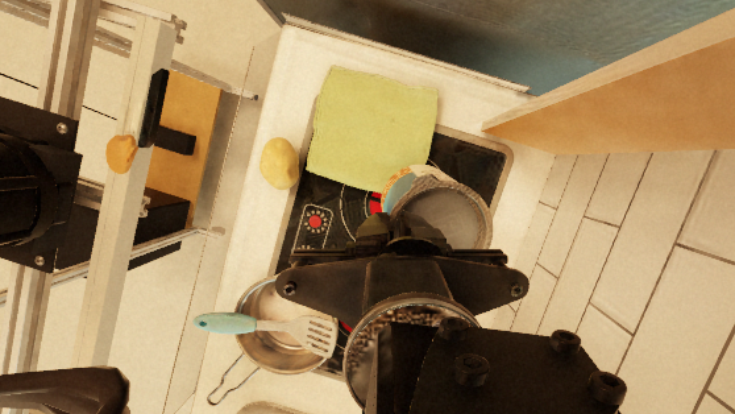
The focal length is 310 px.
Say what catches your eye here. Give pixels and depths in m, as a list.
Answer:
- green cloth (385, 129): 0.284 m
- grey spatula (212, 321): 0.288 m
- silver metal pot (281, 344): 0.333 m
- yellow potato (282, 174): 0.280 m

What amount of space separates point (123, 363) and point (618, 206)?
1.518 m

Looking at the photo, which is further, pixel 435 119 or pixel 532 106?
pixel 435 119

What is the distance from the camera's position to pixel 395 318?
0.270 ft

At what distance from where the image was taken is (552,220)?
259 mm

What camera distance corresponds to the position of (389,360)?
2.63 inches

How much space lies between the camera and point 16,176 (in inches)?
9.45

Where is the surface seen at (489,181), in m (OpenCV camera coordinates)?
(0.116, -0.024, 0.290)

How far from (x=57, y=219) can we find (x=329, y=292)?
0.941 feet

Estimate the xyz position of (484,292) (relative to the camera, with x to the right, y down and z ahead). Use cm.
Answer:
(4.8, 3.4, 12.7)

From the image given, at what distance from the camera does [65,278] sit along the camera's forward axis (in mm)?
614

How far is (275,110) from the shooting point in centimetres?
30.4

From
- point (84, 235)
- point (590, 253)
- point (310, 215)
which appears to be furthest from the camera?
point (84, 235)

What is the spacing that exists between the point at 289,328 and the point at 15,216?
22.2cm

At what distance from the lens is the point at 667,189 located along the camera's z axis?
0.158 m

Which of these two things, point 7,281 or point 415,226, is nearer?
point 415,226

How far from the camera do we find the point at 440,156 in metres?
0.291

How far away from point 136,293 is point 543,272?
130.1 cm
